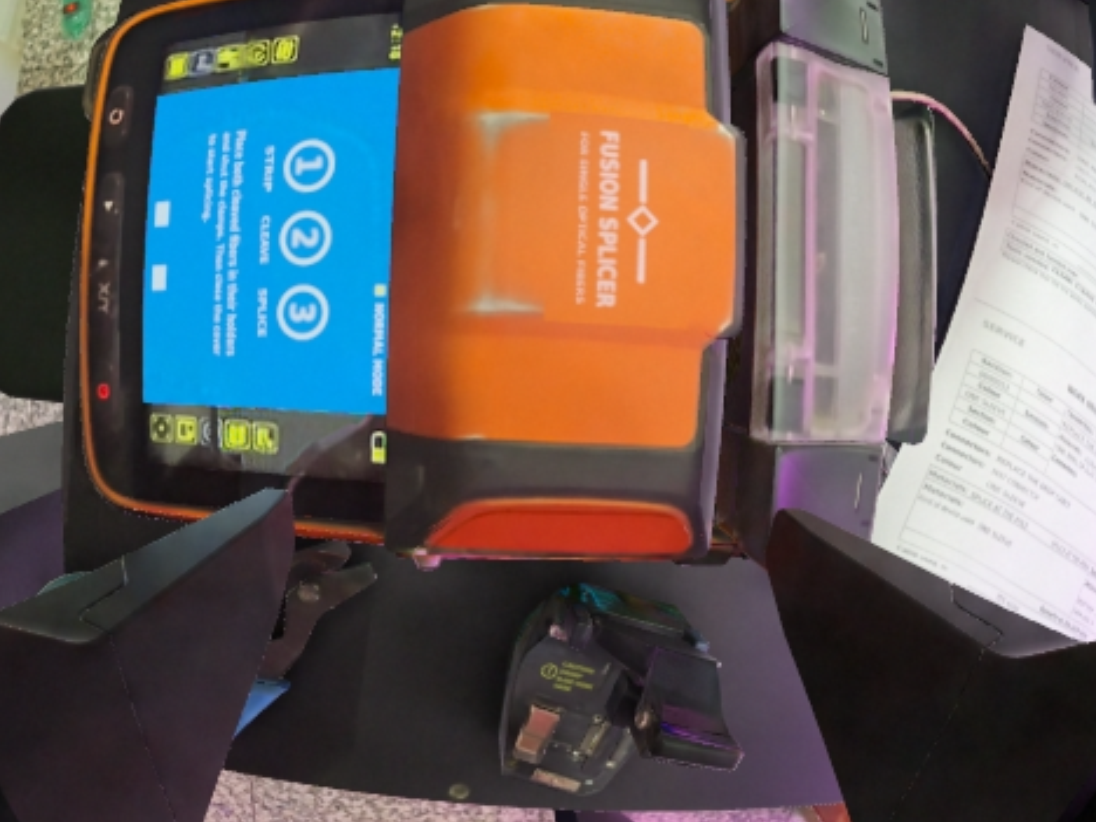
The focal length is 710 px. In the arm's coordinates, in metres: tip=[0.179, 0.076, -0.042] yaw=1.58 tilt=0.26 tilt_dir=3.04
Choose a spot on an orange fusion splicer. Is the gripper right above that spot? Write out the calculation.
Orange fusion splicer: at (286, 186)
Going straight down, the gripper lands at: (528, 507)
Gap right in the image ≈ -0.055 m
Gap up in the image ≈ 0.064 m
Image right, in the arm's axes = (cos(yaw), sin(yaw)) = (cos(1.58), sin(1.58)) = (-0.009, 1.000)
Image up, in the arm's axes = (-sin(yaw), cos(yaw)) = (-1.000, -0.009)
Move = gap right * image right + gap up * image up = -0.055 * (-0.009, 1.000) + 0.064 * (-1.000, -0.009) = (-0.064, -0.056) m
New position = tip + move = (0.179, 0.076) + (-0.064, -0.056) = (0.115, 0.020) m
Distance to move = sqrt((-0.064)^2 + (-0.056)^2) = 0.085 m
Lined up (within 0.02 m)? 0.085 >= 0.02, so no
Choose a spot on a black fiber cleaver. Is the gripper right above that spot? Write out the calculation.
Black fiber cleaver: at (567, 717)
Going straight down, the gripper lands at: (528, 507)
Gap right in the image ≈ 0.028 m
Gap up in the image ≈ -0.098 m
Image right, in the arm's axes = (cos(yaw), sin(yaw)) = (cos(1.58), sin(1.58)) = (-0.009, 1.000)
Image up, in the arm's axes = (-sin(yaw), cos(yaw)) = (-1.000, -0.009)
Move = gap right * image right + gap up * image up = 0.028 * (-0.009, 1.000) + (-0.098) * (-1.000, -0.009) = (0.098, 0.029) m
New position = tip + move = (0.179, 0.076) + (0.098, 0.029) = (0.277, 0.105) m
Distance to move = sqrt(0.098^2 + 0.029^2) = 0.102 m
Lined up (within 0.02 m)? 0.102 >= 0.02, so no
